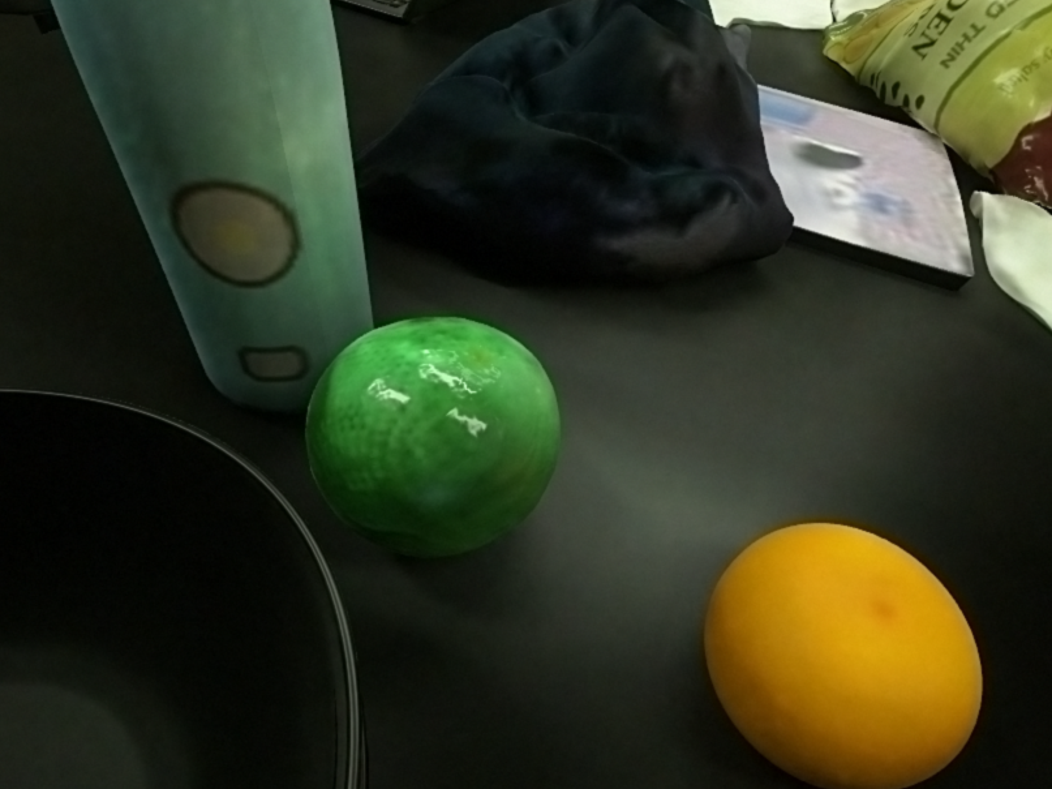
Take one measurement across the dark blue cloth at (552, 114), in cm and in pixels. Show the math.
True size ≈ 15.5 cm
Endpoints: (530, 15), (591, 281)
Apparent size = √((591 − 530)² + (281 − 15)²) = 273 px
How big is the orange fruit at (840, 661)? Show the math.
True size ≈ 7.2 cm
Endpoints: (754, 748), (930, 572)
Apparent size = √((930 − 754)² + (748 − 572)²) = 249 px
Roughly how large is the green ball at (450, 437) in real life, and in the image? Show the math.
True size ≈ 7.5 cm
Endpoints: (306, 437), (560, 437)
Apparent size = 560 − 306 = 254 px
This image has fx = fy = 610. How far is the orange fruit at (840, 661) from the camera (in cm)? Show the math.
Distance = focal length × true size ÷ apparent size = 610 × 7.2 ÷ 249 = 17.6 cm
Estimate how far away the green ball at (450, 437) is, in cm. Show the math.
Distance = focal length × true size ÷ apparent size = 610 × 7.5 ÷ 254 = 18.0 cm
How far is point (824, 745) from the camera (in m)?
0.156
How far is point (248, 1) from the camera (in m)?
0.147
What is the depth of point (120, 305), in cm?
27.9
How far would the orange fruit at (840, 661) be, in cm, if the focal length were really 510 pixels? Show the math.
Distance = focal length × true size ÷ apparent size = 510 × 7.2 ÷ 249 = 14.7 cm
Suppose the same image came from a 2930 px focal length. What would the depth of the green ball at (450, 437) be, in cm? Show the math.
Distance = focal length × true size ÷ apparent size = 2930 × 7.5 ÷ 254 = 86.5 cm
